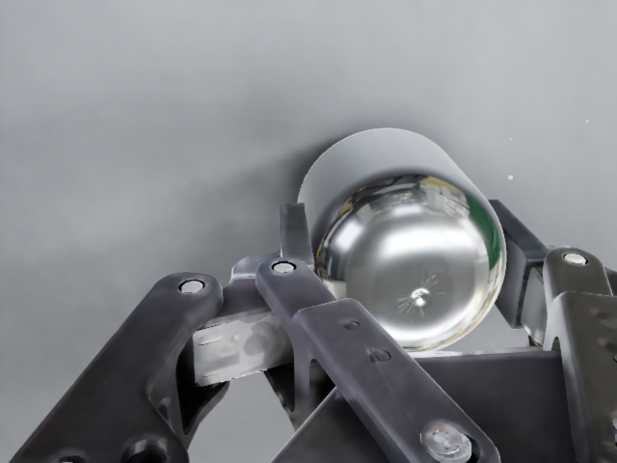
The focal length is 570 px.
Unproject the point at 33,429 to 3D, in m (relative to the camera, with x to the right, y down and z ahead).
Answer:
(-0.106, 0.076, 0.218)

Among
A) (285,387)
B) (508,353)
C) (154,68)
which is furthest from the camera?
(154,68)

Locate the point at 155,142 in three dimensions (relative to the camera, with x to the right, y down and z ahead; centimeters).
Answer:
(-4.7, -2.7, 17.3)

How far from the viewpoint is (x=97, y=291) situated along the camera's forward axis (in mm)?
194

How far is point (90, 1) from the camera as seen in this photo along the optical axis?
15.5 centimetres

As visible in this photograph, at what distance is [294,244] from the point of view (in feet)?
0.449

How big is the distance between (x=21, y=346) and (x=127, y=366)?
13.3 cm

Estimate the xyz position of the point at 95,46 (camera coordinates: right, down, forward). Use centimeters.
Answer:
(-6.0, -5.2, 16.0)

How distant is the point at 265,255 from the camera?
139 mm

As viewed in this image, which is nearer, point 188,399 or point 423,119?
point 188,399

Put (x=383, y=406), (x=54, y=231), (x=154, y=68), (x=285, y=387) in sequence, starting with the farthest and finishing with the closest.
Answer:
(x=54, y=231) → (x=154, y=68) → (x=285, y=387) → (x=383, y=406)

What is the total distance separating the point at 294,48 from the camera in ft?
0.537

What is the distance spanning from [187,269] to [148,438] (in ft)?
0.386

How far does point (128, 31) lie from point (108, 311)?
3.71 inches

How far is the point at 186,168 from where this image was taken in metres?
0.177

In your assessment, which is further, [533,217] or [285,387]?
[533,217]

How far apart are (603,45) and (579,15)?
0.012 m

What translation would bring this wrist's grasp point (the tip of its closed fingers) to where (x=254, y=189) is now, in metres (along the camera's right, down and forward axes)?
(-0.040, -0.012, 0.011)

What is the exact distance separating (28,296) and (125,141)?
67 millimetres

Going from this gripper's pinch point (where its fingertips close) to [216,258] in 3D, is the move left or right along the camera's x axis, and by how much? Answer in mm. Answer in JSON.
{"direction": "left", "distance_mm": 54}

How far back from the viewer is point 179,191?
0.591ft

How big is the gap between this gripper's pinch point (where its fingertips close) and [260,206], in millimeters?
41

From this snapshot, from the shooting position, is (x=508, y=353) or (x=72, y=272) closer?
(x=508, y=353)

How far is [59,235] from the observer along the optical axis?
0.184m

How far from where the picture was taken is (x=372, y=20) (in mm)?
162

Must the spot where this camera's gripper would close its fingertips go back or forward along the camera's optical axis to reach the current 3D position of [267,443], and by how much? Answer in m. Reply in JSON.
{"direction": "forward", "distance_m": 0.058}

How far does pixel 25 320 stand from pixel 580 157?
0.195 m
